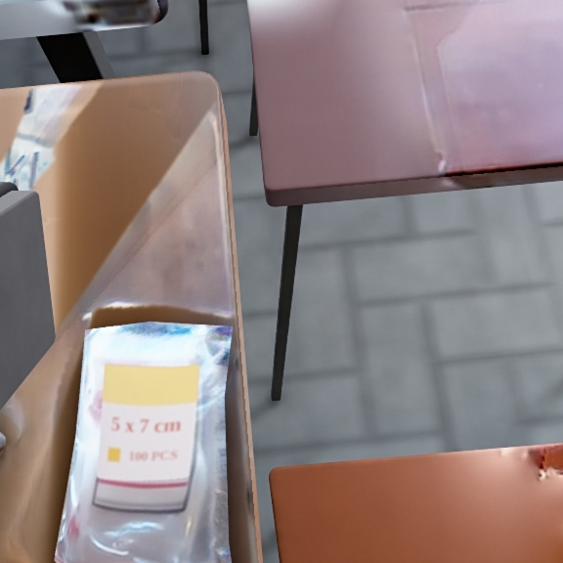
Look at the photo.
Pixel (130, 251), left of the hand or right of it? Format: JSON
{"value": "left"}
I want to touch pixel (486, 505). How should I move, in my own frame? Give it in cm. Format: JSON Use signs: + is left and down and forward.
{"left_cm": -10.0, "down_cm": 26.2, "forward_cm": 30.6}
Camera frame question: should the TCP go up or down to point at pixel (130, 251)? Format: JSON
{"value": "down"}
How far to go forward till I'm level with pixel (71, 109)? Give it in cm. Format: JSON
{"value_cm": 30.5}
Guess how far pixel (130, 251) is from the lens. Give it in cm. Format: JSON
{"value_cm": 37.3}
